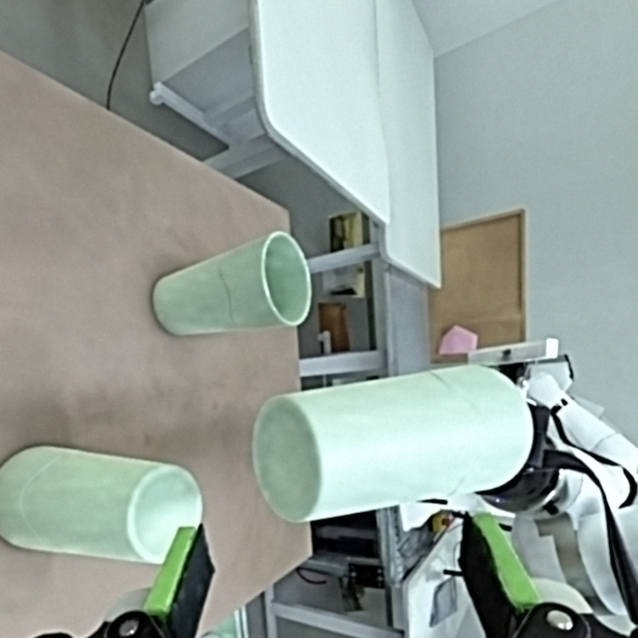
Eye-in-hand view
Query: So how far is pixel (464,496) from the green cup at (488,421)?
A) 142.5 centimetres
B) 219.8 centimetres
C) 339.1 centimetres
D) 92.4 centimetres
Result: A
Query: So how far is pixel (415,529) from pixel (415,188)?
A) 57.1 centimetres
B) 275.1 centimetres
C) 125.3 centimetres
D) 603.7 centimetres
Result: C
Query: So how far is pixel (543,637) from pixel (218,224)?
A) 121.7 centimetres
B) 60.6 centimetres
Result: B
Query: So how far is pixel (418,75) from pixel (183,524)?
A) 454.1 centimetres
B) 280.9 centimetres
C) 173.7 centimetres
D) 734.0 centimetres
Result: C
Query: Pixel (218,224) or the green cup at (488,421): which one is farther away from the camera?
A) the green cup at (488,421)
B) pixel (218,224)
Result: B
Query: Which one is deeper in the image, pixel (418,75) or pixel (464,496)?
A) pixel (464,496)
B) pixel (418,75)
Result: B
